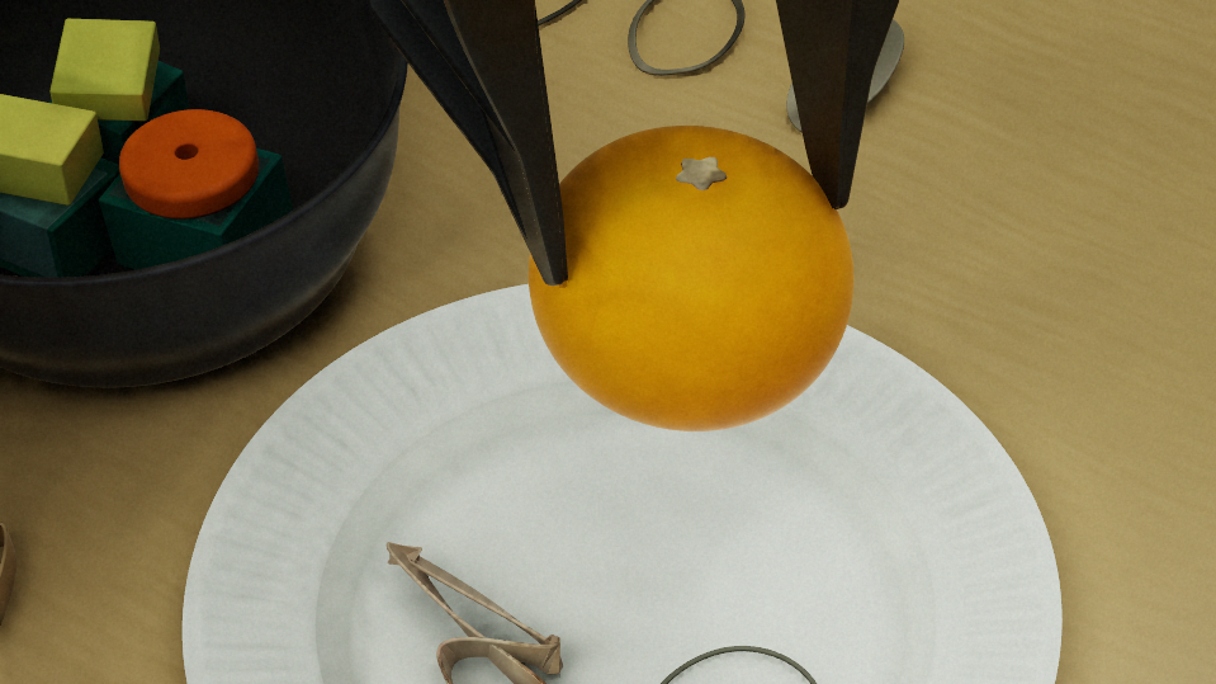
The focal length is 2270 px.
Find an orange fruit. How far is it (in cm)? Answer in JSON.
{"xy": [680, 225], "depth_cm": 50.0}
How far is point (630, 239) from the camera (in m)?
0.500
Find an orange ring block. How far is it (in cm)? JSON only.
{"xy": [187, 144], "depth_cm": 65.3}
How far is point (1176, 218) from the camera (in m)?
0.719
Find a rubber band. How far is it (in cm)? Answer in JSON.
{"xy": [468, 646], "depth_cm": 58.7}
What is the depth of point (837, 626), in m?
0.609
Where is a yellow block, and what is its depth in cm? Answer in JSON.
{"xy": [116, 81], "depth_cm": 65.7}
